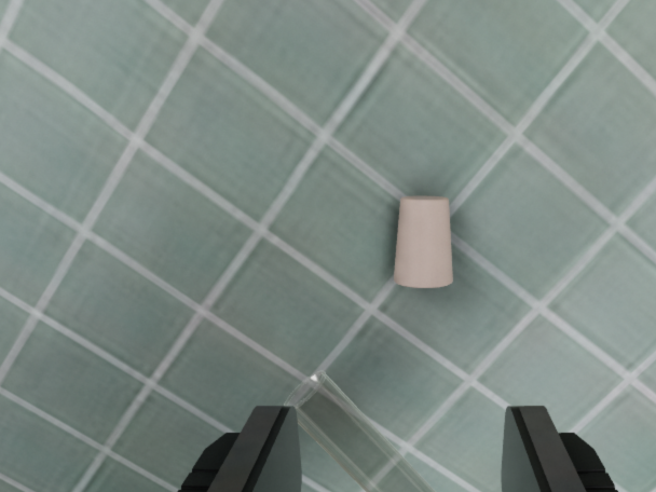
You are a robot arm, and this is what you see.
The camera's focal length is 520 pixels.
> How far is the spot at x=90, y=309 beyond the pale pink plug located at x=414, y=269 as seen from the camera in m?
0.043
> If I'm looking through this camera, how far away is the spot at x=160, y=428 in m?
0.212
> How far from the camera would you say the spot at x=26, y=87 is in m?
0.185
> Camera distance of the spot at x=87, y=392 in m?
0.212
